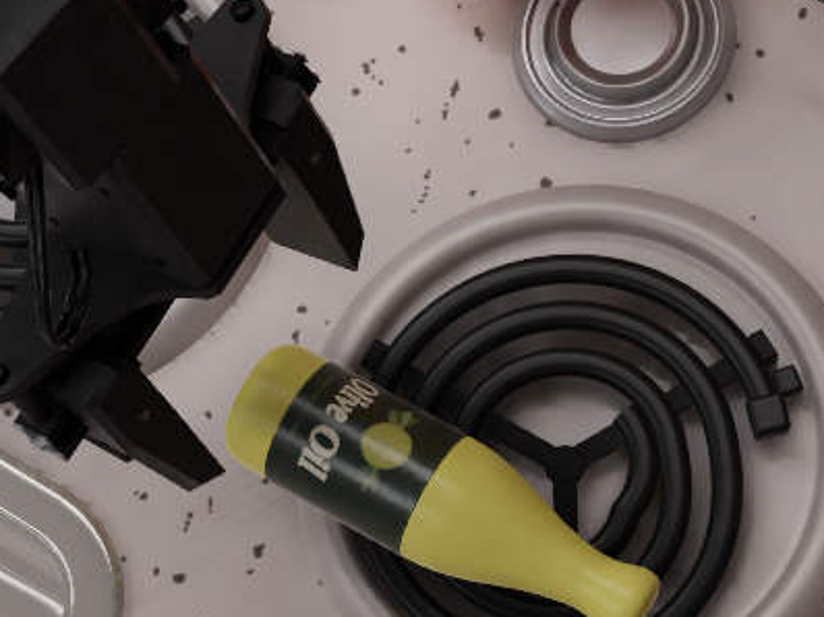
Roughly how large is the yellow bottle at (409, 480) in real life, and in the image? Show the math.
Physical size ≈ 10.7 cm
Edges: (242, 386), (645, 615)
Size in the image = sqrt((645 - 242)^2 + (615 - 386)^2) = 464 px
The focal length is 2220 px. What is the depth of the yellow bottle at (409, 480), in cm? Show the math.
Depth = focal length * physical size / size in the image = 2220 * 10.7 / 464 = 51.2 cm
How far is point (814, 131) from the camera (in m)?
0.55
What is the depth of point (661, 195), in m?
0.55
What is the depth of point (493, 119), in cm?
57.4
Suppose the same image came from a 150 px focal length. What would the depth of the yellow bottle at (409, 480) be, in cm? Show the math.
Depth = focal length * physical size / size in the image = 150 * 10.7 / 464 = 3.5 cm
